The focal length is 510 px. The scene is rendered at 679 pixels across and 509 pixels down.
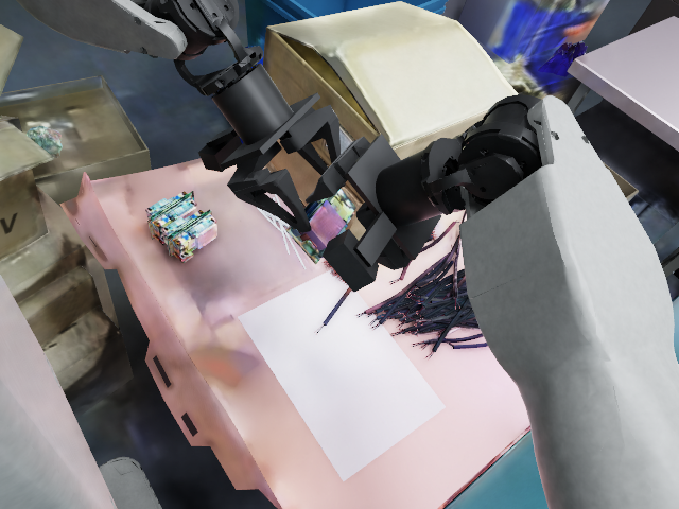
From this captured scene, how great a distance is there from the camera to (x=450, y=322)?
33.82 inches

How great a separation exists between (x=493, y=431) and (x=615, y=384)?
54.5 cm

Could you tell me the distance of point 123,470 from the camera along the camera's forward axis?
1114mm

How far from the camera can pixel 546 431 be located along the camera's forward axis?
30.3 cm

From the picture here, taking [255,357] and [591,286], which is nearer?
[591,286]

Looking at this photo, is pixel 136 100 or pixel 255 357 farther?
pixel 136 100

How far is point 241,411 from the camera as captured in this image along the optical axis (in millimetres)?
729

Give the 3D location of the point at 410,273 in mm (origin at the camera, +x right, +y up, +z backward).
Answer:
(128, -34, -930)

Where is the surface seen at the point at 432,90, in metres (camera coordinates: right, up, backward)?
(0.146, 0.257, -0.807)

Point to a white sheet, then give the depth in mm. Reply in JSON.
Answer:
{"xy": [353, 393], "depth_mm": 774}

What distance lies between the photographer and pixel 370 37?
0.82 m

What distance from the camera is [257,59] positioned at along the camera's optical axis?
45.6cm

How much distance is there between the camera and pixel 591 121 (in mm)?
1800

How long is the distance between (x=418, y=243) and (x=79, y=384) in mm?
1119

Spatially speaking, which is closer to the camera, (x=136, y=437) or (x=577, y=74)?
(x=136, y=437)

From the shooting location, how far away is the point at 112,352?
50.81 inches

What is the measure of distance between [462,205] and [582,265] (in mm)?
143

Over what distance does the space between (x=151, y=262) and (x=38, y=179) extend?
799 millimetres

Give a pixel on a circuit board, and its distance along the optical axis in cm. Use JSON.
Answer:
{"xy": [191, 240], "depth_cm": 84.2}
